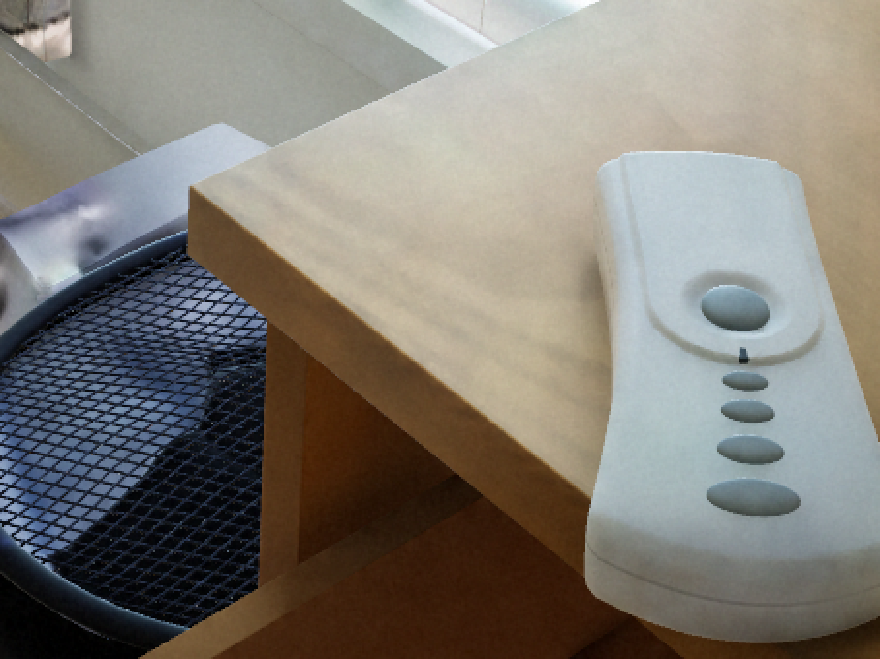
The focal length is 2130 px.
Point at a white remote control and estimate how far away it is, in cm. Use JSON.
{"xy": [702, 499], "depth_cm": 40.2}
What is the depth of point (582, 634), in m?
0.692
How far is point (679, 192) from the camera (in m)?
0.474
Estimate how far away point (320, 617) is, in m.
0.579
